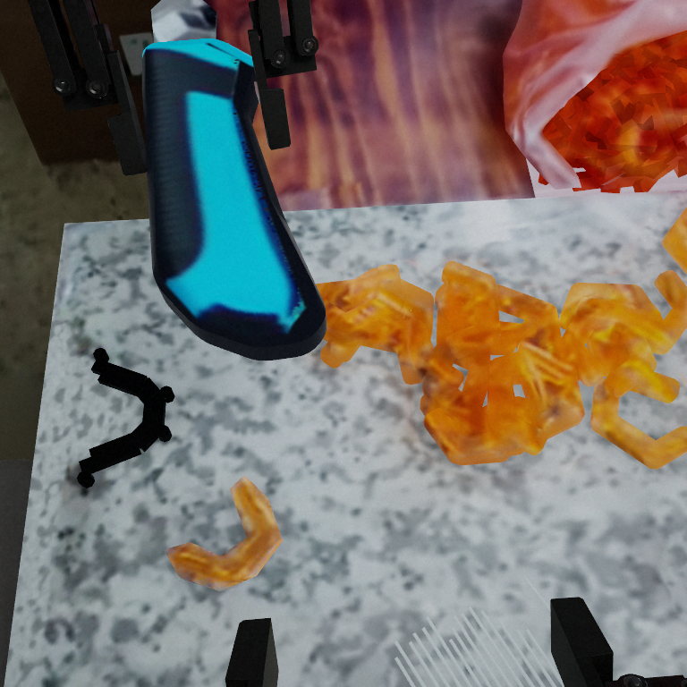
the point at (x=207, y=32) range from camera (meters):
0.28
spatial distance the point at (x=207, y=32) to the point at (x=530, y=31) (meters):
0.20
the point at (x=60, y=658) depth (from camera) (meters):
0.25
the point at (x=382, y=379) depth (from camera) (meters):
0.30
